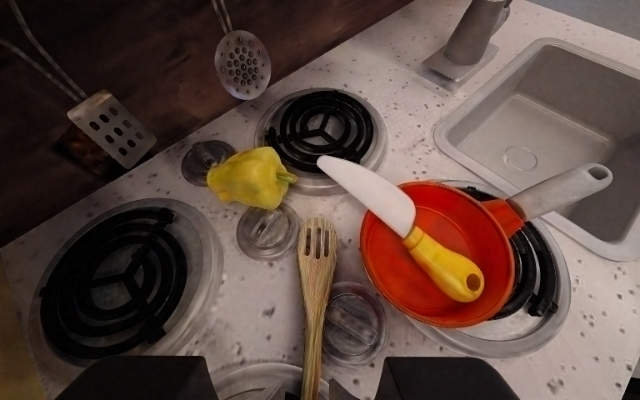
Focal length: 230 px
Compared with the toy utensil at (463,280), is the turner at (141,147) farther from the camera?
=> yep
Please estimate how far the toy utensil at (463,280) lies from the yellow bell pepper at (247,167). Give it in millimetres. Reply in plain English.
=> I'd say 155 millimetres.
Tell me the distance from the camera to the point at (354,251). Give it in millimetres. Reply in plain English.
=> Its depth is about 190 millimetres.
